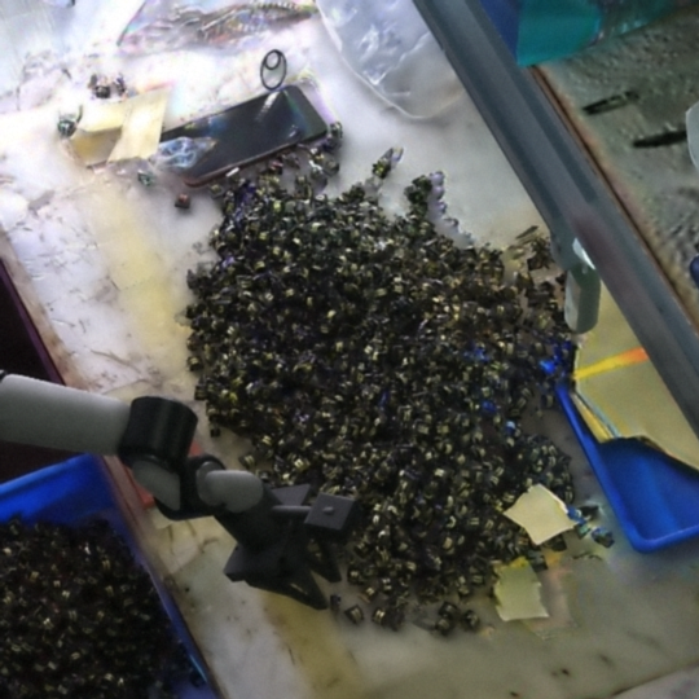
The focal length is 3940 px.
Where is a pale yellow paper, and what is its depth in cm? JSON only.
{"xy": [122, 141], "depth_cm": 406.0}
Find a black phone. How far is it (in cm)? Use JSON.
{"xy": [258, 137], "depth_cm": 408.0}
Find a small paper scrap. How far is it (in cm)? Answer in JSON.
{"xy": [537, 517], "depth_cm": 380.1}
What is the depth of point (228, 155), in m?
4.065
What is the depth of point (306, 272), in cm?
389.7
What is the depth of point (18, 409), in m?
3.602
